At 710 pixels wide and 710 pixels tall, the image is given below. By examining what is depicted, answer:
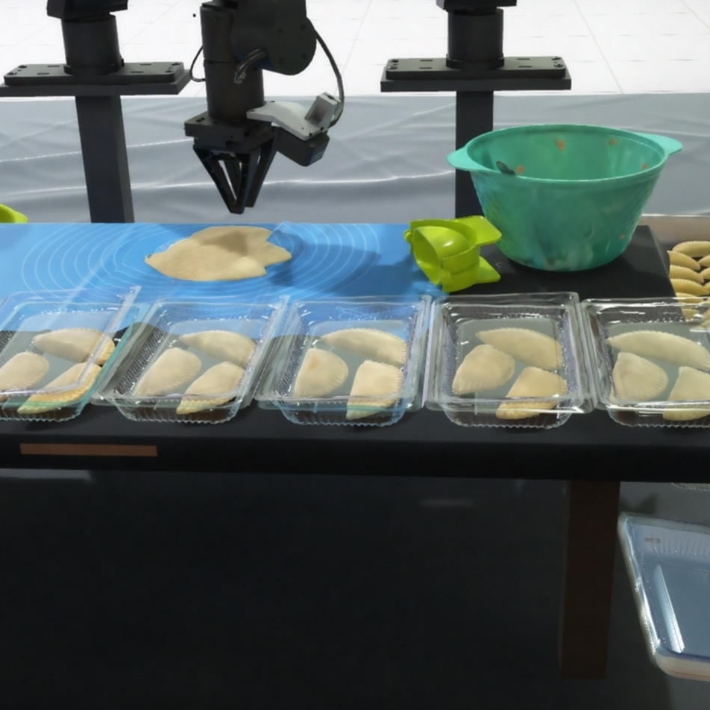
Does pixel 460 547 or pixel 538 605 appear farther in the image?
pixel 460 547

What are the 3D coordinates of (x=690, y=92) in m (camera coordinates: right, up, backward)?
(0.702, 0.549, -2.525)

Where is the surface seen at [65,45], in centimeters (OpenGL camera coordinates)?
(-33.0, 35.3, -137.2)

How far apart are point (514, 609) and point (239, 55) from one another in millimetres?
564

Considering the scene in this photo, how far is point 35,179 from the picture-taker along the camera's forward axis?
2.11 m

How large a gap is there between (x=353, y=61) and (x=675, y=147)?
187.3 centimetres

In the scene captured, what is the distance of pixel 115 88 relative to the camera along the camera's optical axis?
1.37m

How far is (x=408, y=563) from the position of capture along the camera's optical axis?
3.671 feet

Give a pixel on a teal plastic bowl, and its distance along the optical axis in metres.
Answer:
[593, 204], 1.059 metres

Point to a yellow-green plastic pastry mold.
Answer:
[453, 250]

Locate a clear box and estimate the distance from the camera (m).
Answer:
(158, 353), 0.951 m

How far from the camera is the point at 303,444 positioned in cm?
85.9

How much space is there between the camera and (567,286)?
109.9cm

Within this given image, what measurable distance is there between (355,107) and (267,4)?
140.8 cm

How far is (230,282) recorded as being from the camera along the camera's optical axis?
3.701ft

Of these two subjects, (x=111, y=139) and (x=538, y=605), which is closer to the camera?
(x=538, y=605)

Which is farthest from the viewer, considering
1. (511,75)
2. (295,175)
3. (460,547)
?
(295,175)

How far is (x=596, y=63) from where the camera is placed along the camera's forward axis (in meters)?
2.81

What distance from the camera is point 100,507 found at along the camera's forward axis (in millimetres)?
1217

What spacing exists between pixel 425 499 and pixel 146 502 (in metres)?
0.28

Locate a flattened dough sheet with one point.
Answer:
[215,248]
